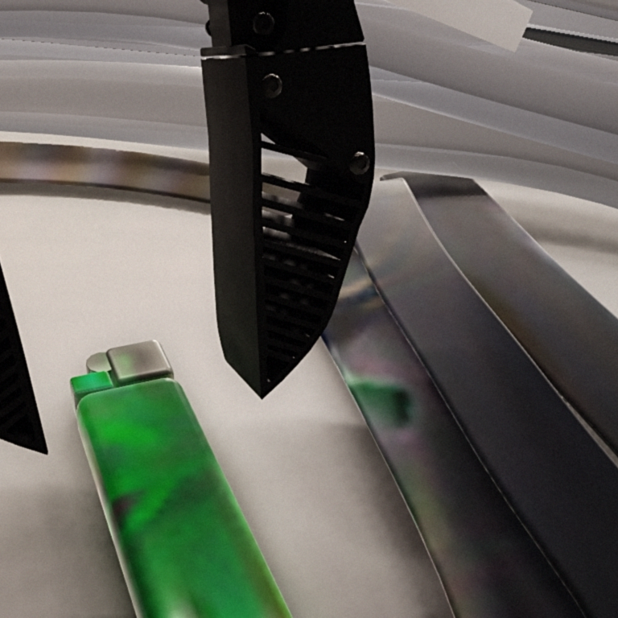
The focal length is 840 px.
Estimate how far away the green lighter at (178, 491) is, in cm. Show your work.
Physical size: about 2.3 cm
Edge pixels: (108, 526), (222, 471)
Size in the image = sqrt((222 - 108)^2 + (526 - 471)^2) = 127 px
Distance from the camera = focal length * physical size / size in the image = 840 * 2.3 / 127 = 15.2 cm
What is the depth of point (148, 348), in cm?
18.4
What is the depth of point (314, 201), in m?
0.169
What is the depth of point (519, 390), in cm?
16.5
